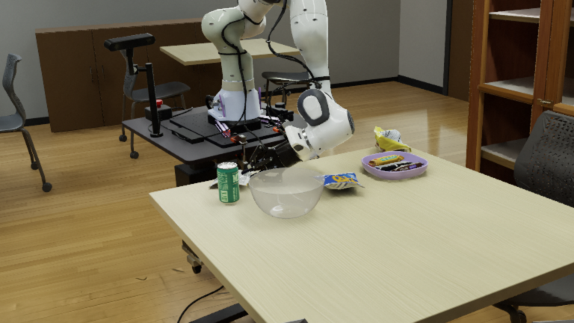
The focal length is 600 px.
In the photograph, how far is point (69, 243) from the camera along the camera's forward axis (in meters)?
3.141

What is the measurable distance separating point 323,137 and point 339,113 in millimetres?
80

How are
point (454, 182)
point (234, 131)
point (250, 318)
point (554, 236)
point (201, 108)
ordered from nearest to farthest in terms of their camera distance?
point (554, 236), point (454, 182), point (234, 131), point (250, 318), point (201, 108)

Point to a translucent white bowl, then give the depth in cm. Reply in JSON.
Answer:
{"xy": [273, 190], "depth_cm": 165.4}

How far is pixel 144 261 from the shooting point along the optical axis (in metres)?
2.911

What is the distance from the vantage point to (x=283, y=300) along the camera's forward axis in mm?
1181

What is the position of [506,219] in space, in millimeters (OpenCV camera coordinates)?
(546, 144, 1503)

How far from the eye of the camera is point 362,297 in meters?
1.179

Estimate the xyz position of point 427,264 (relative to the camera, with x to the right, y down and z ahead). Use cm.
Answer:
(30.1, 22.1, 129.9)

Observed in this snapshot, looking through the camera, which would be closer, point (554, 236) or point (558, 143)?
point (554, 236)

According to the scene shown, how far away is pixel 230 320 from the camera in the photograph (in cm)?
225.6

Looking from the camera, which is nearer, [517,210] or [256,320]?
[256,320]

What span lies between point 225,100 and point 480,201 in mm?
967

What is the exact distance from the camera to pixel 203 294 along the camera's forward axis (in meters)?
2.594

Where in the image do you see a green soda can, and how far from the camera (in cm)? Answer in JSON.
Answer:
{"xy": [226, 174], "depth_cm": 162.3}

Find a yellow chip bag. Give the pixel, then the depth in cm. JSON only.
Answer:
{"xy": [383, 142], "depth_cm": 199.5}

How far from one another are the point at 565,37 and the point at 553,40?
0.164ft

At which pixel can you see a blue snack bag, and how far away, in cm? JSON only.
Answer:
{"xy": [345, 179], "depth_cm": 168.9}

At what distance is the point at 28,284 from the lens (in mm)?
2741

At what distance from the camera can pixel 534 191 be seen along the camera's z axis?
1.974 metres

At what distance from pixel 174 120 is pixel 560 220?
145.1 cm
